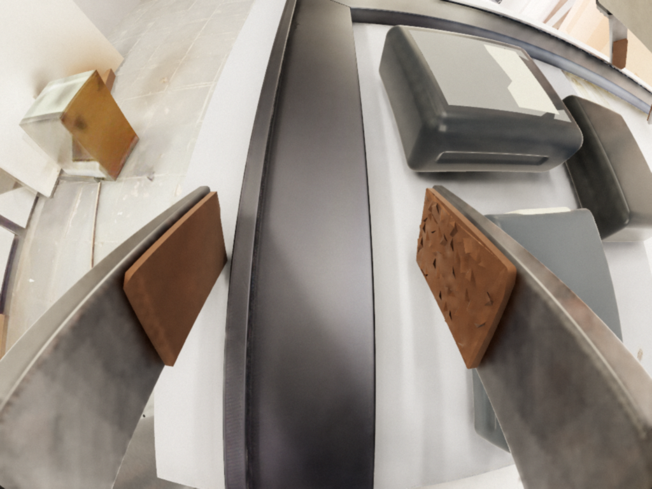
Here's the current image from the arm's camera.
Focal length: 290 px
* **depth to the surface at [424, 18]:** 6.3 inches.
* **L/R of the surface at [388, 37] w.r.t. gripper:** Right.
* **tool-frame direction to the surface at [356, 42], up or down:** Up.
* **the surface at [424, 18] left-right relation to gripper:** Right.
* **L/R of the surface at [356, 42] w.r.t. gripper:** Right.
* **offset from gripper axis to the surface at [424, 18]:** Right: 2.8 inches, up: 4.2 inches.
